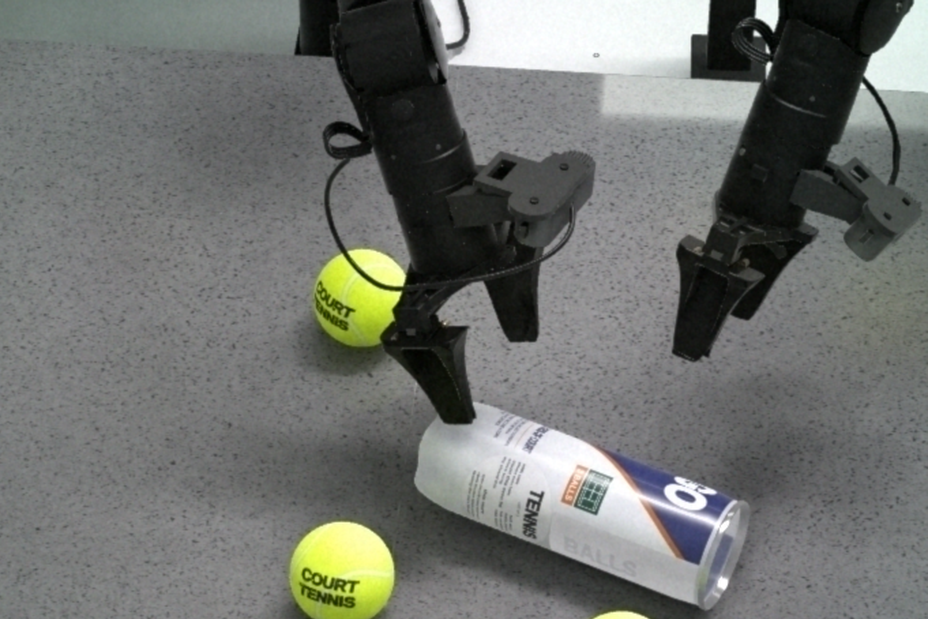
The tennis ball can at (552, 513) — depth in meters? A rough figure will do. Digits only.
2.0

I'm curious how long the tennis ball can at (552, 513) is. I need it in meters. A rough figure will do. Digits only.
0.2

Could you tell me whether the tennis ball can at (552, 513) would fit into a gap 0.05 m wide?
No

